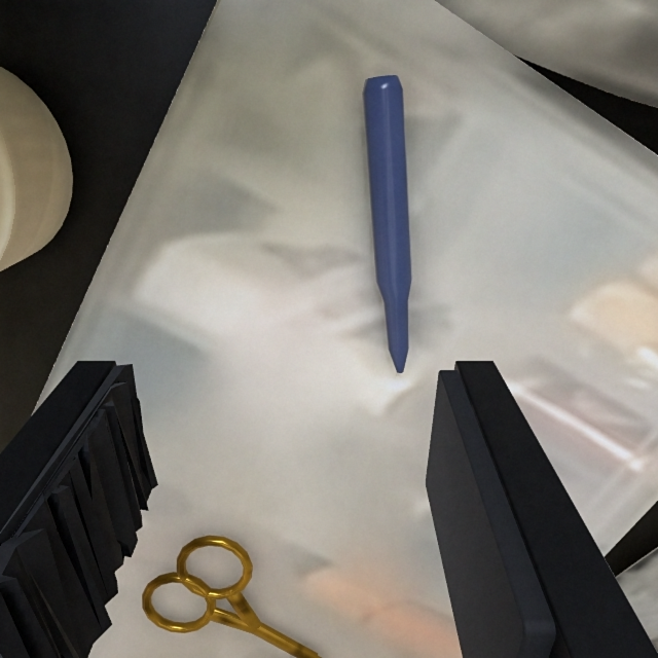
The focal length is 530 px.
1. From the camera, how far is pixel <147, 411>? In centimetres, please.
16.2cm.
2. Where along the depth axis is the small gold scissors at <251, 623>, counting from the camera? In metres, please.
0.185m.
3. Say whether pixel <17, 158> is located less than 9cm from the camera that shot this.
No.
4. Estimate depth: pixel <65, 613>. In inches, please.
2.6in.
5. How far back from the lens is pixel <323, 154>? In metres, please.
0.137m.
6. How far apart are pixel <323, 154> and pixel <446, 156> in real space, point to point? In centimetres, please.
3.2cm.
